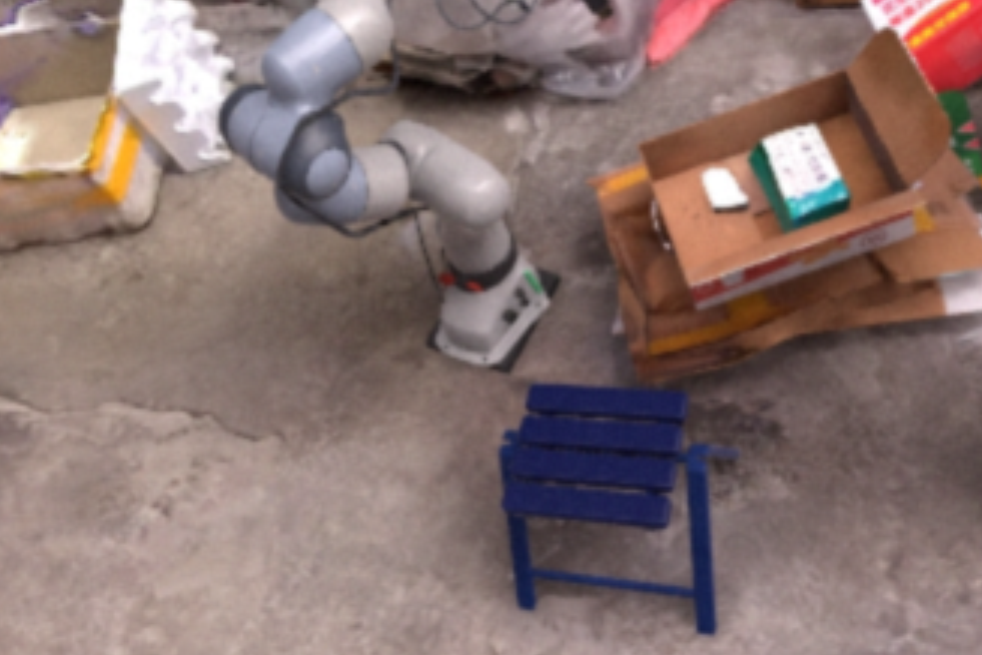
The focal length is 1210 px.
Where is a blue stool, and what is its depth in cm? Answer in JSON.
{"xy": [641, 458], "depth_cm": 162.6}
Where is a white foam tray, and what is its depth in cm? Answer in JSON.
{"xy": [184, 97], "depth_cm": 253.5}
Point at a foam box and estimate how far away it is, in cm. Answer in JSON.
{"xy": [31, 172], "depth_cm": 239.7}
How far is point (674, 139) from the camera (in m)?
1.91
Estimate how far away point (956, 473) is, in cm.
172.5
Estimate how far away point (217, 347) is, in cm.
232.1
